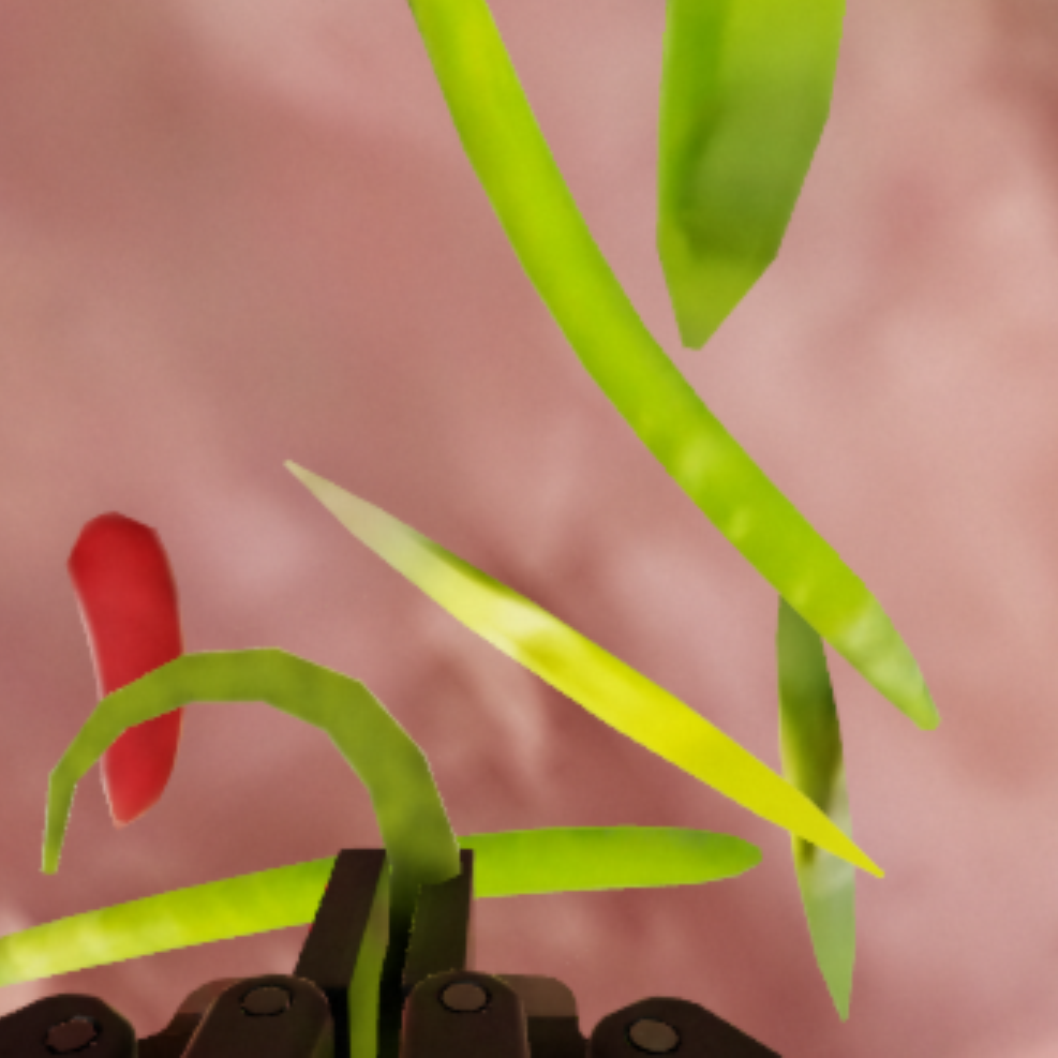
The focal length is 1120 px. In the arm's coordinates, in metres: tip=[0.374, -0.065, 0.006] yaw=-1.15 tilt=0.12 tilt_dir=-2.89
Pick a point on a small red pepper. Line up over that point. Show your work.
Small red pepper: at (139, 593)
Spot straight below the gripper: (444, 731)
Offset right in the image ≈ -0.052 m
Offset up in the image ≈ 0.032 m
Image right, in the arm's axes = (cos(yaw), sin(yaw)) = (cos(-1.15), sin(-1.15)) = (0.408, -0.913)
Image up, in the arm's axes = (-sin(yaw), cos(yaw)) = (0.913, 0.408)
Move = offset right * image right + offset up * image up = -0.052 * (0.408, -0.913) + 0.032 * (0.913, 0.408) = (0.008, 0.061) m
New position = tip + move = (0.374, -0.065) + (0.008, 0.061) = (0.382, -0.004) m
Length of the move = sqrt(0.008^2 + 0.061^2) = 0.062 m
Lined up before moving (within 0.02 m)? 0.062 >= 0.02, so no
